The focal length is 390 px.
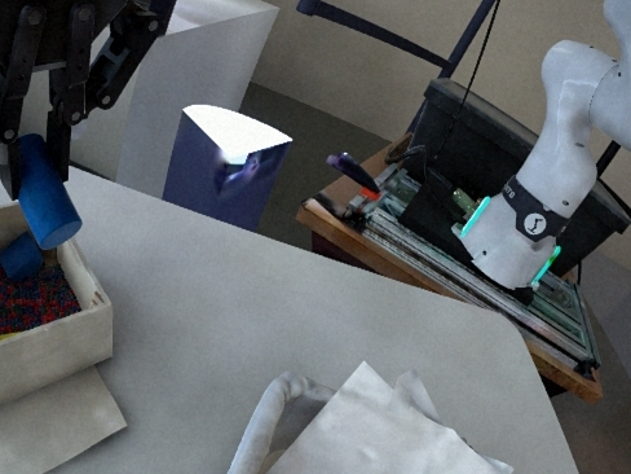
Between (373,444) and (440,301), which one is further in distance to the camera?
(440,301)

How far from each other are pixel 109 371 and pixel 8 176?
16.5 cm

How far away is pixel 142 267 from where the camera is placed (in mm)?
357

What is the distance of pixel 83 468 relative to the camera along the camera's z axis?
0.198m

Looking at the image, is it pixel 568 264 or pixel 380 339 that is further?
pixel 568 264

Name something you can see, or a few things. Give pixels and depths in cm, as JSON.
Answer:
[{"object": "blue cylinder", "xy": [51, 224], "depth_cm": 17.4}]

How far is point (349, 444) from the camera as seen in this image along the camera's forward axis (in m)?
0.214

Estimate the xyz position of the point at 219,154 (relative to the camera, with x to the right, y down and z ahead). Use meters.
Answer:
(-0.198, -0.166, 0.777)

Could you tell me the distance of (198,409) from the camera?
271 millimetres

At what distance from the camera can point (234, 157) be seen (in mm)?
758

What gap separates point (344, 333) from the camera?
0.398m

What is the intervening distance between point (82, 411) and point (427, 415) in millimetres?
235

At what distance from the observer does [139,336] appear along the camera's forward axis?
29.9 centimetres

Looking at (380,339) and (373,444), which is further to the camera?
(380,339)

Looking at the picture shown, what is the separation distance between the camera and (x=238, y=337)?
342 mm

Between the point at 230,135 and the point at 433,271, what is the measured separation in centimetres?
51.8

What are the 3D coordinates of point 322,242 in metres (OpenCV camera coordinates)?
(0.011, 0.009, 0.626)

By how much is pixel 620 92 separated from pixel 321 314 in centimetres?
47.2
